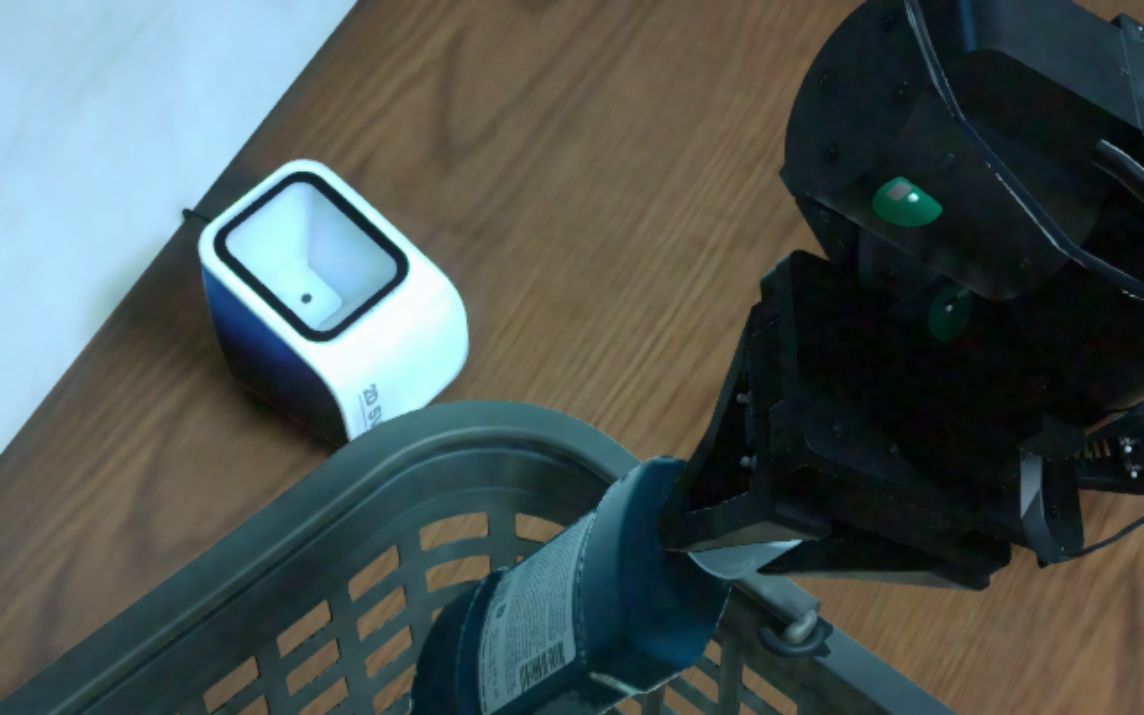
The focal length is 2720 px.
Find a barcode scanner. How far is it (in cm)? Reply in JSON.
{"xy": [315, 283], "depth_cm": 137.5}
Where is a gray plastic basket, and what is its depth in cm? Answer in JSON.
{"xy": [324, 510], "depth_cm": 97.0}
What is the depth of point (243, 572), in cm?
95.2
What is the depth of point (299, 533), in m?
0.96
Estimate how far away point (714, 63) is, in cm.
154.3
